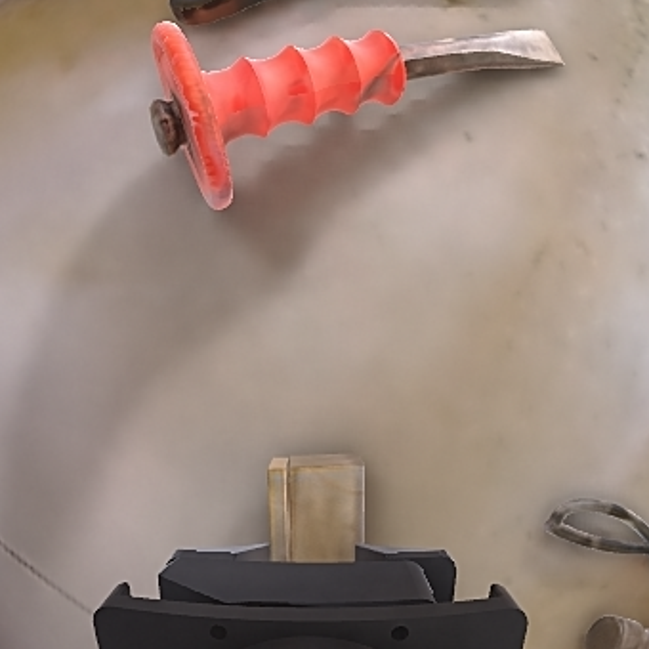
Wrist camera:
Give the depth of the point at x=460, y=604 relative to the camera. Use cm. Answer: 9.2 cm.
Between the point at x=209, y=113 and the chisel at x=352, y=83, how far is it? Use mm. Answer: 65 mm.
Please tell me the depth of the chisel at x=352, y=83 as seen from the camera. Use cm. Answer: 16.8 cm.
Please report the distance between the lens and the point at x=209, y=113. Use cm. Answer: 13.3 cm.
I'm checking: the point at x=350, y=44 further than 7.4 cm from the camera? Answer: Yes.
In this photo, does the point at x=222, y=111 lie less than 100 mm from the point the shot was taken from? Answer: No.
